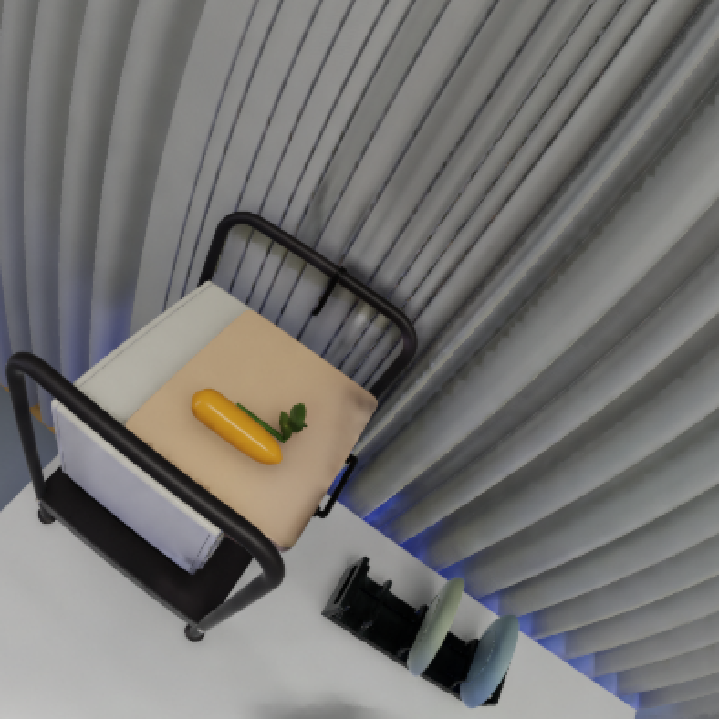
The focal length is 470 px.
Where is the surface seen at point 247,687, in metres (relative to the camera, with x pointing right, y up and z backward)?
(-0.169, -0.524, -0.616)

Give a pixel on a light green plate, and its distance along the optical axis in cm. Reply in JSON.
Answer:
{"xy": [418, 652], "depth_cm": 66.0}

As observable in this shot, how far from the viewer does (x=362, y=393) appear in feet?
2.187

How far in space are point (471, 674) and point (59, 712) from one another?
2.330 ft

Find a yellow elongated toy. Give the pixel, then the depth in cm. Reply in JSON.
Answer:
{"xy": [210, 409], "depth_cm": 49.3}

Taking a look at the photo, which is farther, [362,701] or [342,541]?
[342,541]

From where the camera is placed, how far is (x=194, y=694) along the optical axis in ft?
1.869

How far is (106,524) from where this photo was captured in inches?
23.17

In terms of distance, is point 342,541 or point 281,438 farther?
point 342,541

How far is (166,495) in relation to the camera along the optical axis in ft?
1.512

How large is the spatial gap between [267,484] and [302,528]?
6.3 centimetres

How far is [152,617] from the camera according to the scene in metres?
0.620

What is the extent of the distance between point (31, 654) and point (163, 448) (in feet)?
1.424

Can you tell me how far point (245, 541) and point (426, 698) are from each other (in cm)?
67.6

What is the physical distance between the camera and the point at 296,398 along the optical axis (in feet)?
1.986

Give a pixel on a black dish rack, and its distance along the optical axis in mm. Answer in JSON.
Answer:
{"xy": [384, 621], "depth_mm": 794}

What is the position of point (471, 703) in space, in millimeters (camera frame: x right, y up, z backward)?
(220, -584, -658)

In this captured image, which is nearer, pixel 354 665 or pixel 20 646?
pixel 20 646

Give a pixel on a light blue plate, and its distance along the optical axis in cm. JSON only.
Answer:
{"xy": [495, 665], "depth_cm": 65.7}

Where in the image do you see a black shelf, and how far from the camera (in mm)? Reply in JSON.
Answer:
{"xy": [187, 599], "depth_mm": 577}

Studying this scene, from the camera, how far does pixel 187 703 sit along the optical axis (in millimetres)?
555

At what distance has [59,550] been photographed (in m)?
0.611
